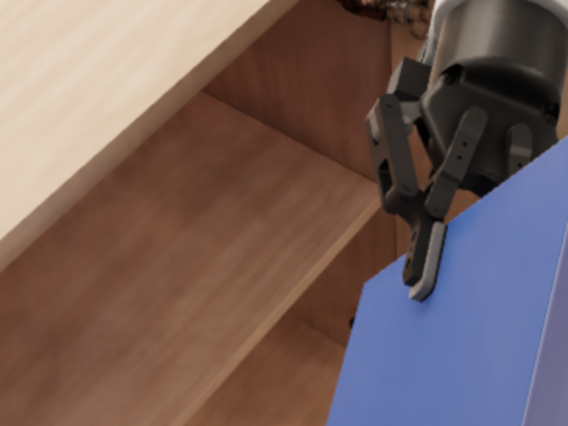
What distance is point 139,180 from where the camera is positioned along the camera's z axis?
4.110 ft

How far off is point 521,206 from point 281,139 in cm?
83.3

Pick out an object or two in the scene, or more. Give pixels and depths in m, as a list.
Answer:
- blue folder (445, 379): 0.467 m

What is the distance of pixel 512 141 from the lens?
1.872 feet

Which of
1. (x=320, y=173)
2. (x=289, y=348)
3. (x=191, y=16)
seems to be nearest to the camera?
(x=191, y=16)

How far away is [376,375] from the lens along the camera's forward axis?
1.931 feet

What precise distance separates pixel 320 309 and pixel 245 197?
0.373 meters

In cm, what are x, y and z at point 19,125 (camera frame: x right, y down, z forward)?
(-17.6, -5.8, 74.3)

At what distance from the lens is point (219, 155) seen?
1.264 m

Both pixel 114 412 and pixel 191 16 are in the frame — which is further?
pixel 114 412

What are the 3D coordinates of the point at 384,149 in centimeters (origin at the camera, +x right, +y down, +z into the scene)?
(5.2, -3.3, 56.4)

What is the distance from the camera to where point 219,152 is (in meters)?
1.267

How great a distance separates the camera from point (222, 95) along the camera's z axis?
131.2cm

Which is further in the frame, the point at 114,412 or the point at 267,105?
the point at 267,105

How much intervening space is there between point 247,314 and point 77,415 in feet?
0.638

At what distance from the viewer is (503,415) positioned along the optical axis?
38.6cm

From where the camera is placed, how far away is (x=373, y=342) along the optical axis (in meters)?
0.621

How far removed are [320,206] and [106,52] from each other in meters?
0.465
